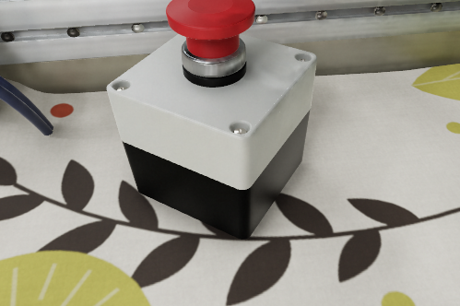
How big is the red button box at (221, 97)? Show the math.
Real span: about 9.9 cm
Endpoints: (152, 199), (262, 39)
Apparent span = sqrt((262 - 152)^2 + (199 - 39)^2) = 194 px
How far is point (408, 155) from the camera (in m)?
0.251
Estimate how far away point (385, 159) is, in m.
0.248
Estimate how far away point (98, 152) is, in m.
0.256
